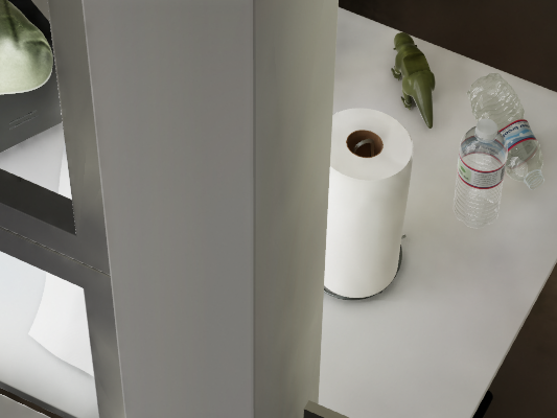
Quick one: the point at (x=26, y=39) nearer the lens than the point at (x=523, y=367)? yes
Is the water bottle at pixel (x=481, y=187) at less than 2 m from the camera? no
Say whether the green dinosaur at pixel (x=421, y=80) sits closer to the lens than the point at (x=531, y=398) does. yes
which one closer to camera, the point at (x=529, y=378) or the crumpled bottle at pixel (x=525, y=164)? the crumpled bottle at pixel (x=525, y=164)
